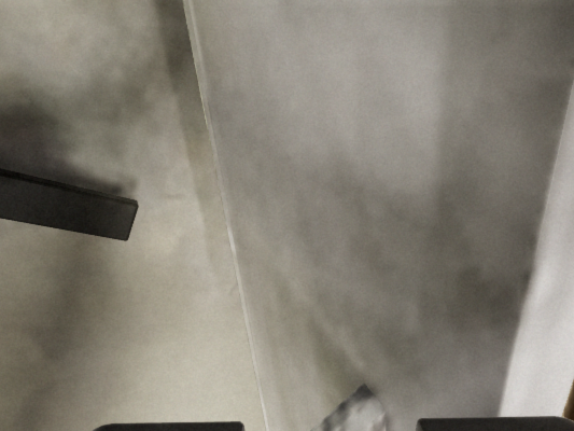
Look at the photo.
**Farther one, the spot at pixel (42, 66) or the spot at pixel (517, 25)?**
spot at pixel (42, 66)

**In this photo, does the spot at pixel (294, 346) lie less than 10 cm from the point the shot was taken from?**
no

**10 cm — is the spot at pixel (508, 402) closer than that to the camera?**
yes

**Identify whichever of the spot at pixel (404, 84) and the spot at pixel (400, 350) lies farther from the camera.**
spot at pixel (400, 350)

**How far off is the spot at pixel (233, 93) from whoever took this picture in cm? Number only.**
16.2

